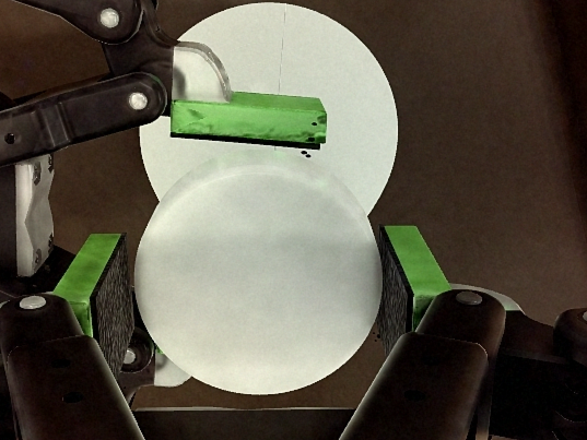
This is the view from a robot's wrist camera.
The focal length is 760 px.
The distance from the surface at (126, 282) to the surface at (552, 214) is 25.1 centimetres.
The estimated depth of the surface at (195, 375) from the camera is 16.5 centimetres.
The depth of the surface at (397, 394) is 8.9 centimetres.
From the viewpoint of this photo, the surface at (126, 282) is 16.1 centimetres away.
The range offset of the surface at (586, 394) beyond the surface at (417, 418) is 3.2 centimetres.
